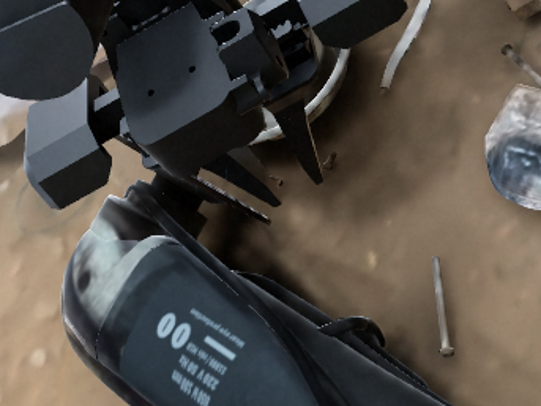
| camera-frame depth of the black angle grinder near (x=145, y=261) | 748 millimetres. |
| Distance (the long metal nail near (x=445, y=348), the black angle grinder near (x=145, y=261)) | 149 millimetres. |
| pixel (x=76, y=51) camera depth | 577 millimetres. |
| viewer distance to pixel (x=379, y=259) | 769 millimetres. |
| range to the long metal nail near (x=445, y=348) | 713 millimetres. |
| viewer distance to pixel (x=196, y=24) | 643 millimetres. |
